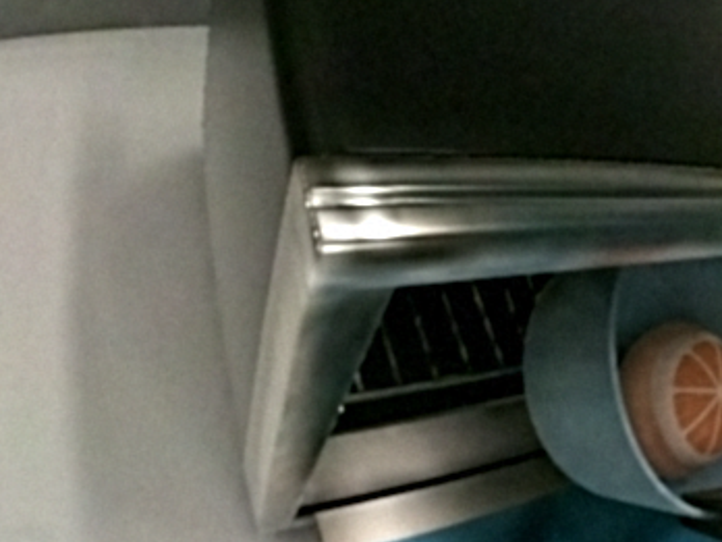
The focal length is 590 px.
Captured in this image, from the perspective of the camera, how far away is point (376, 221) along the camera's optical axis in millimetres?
86

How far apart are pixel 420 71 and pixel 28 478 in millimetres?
243

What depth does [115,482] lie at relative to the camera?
0.24 m

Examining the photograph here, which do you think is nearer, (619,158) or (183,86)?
(619,158)

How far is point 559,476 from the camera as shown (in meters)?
0.24

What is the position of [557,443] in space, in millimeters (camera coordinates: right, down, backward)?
(64, 57, -183)

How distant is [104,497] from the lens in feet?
0.78

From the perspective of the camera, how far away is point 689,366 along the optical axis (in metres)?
0.18

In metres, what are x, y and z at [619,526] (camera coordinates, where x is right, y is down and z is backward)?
(0.114, 0.116, -0.232)

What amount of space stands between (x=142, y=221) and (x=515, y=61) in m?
0.25

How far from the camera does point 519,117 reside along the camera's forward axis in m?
0.11

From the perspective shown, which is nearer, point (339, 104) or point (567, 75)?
point (339, 104)

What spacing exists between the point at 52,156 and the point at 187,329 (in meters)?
0.14

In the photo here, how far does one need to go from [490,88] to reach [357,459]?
0.17 meters

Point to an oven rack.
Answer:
[463, 376]

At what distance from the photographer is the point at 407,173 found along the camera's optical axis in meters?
0.09

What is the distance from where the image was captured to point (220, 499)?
251 mm

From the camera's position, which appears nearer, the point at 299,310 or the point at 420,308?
the point at 299,310
